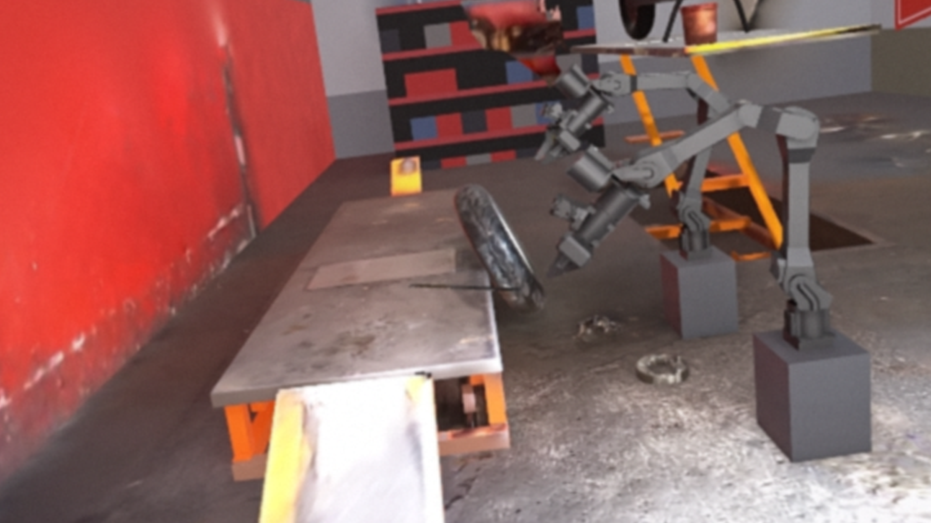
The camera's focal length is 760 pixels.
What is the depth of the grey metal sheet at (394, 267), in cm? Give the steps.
Physical size ≈ 39.2 cm
Edge pixels: (312, 278), (453, 260)
Size in the image = √((453 − 312)² + (278 − 260)²) = 142 px
Depth = focal length × physical size ÷ size in the image = 760 × 39.2 ÷ 142 = 209.8 cm
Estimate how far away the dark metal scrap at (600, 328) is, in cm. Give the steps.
Physical size ≈ 10.9 cm
Edge pixels: (580, 328), (622, 328)
Size in the image = 622 − 580 = 42 px
Depth = focal length × physical size ÷ size in the image = 760 × 10.9 ÷ 42 = 197.2 cm
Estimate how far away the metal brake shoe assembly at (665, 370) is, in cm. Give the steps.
Physical size ≈ 11.2 cm
Edge pixels: (635, 370), (688, 370)
Size in the image = 688 − 635 = 53 px
Depth = focal length × physical size ÷ size in the image = 760 × 11.2 ÷ 53 = 160.6 cm
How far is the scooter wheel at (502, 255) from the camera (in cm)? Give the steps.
Physical size ≈ 39.8 cm
Edge pixels: (461, 186), (537, 313)
Size in the image = √((537 − 461)² + (313 − 186)²) = 148 px
Depth = focal length × physical size ÷ size in the image = 760 × 39.8 ÷ 148 = 204.4 cm
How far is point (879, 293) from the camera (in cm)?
198.0
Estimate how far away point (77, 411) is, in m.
1.856
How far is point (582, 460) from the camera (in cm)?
138.1
